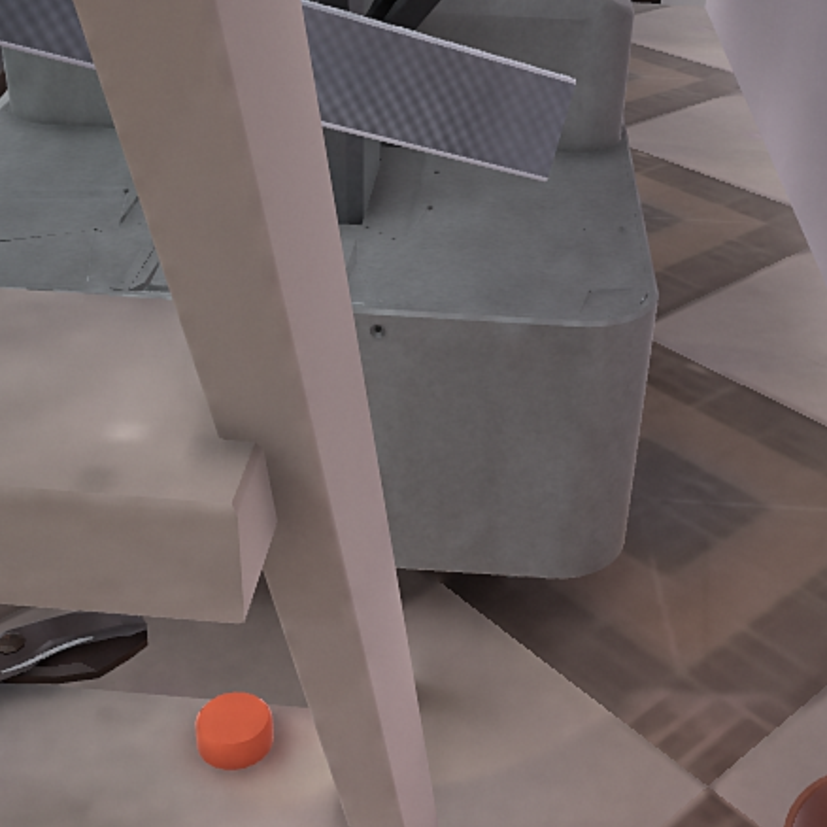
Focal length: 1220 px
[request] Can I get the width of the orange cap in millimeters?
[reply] 28
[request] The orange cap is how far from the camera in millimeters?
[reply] 452
